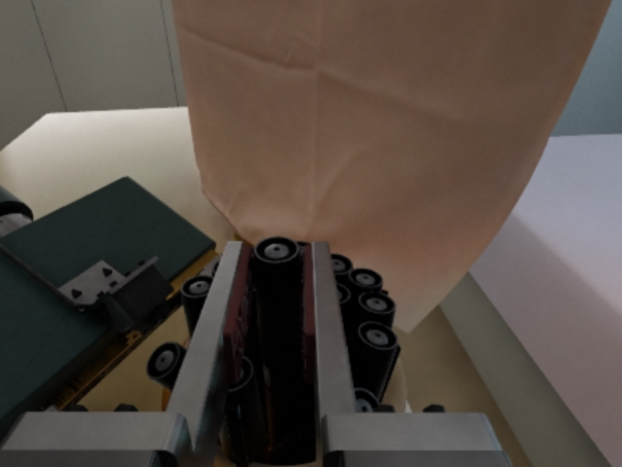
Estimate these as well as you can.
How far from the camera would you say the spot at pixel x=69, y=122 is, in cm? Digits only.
76.5
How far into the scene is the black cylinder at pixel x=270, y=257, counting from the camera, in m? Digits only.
0.117
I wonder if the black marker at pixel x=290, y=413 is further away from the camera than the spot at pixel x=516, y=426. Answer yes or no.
No.
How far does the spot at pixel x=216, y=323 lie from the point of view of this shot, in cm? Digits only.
9.3
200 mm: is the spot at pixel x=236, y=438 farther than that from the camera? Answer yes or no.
No.
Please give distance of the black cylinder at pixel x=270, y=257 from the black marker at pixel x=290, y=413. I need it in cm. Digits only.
7.3
